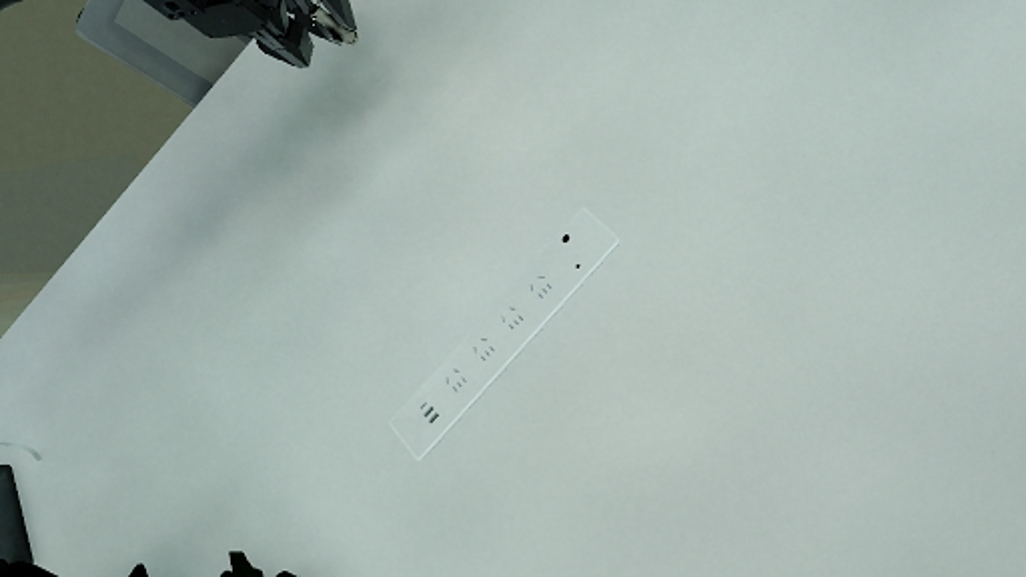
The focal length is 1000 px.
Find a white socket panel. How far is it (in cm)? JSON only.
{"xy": [570, 259], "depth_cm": 96.8}
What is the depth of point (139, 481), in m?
1.150
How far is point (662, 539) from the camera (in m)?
0.841
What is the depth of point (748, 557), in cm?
80.3
